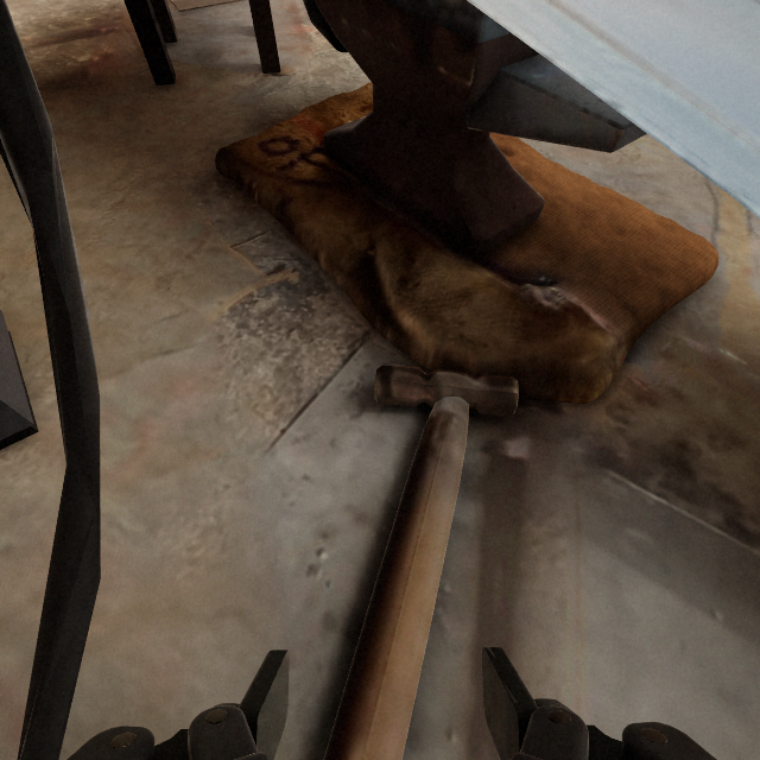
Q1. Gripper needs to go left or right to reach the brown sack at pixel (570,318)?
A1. right

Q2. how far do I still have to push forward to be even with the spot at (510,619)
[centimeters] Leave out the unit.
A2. 11.4

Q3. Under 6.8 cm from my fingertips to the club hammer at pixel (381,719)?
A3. no

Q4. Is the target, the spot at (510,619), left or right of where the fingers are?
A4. right

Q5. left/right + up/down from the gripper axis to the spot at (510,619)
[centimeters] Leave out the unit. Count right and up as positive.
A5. 7.5, -2.6

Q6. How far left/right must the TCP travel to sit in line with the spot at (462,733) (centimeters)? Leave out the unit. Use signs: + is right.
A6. 4.1

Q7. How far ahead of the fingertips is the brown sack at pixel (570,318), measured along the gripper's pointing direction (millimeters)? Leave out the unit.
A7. 173

